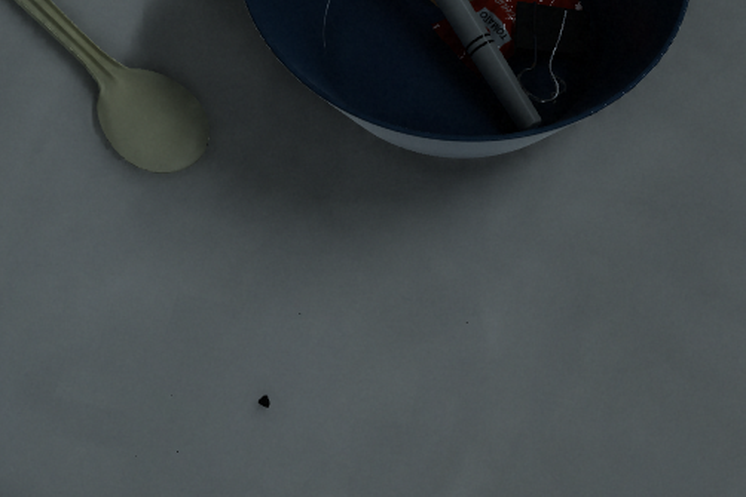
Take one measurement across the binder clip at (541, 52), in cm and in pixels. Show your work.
Actual size ≈ 3.2 cm
Opposite edges: (514, 52), (589, 52)
Size in pixels = 589 − 514 = 75 px
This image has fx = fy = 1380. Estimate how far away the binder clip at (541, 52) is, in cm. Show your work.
Distance from the camera = focal length × actual size / size in pixels = 1380 × 3.2 / 75 = 58.9 cm
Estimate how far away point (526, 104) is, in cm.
55.2
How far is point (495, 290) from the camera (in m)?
0.529
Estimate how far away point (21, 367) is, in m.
0.505
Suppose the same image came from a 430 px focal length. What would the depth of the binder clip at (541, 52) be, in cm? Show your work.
Distance from the camera = focal length × actual size / size in pixels = 430 × 3.2 / 75 = 18.3 cm
